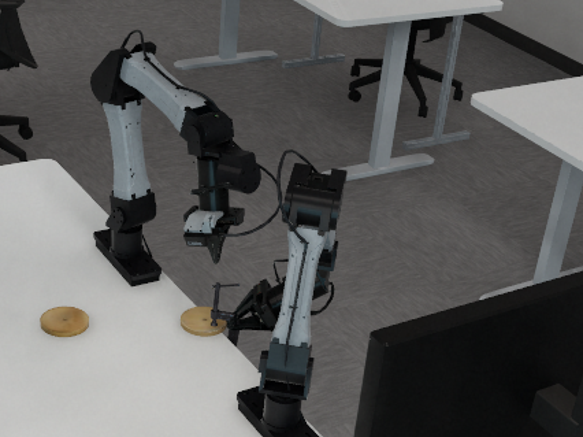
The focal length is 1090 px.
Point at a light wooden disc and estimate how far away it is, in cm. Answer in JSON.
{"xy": [67, 317], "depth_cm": 208.4}
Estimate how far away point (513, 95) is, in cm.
338.2
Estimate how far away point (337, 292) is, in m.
3.664
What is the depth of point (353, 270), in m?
3.798
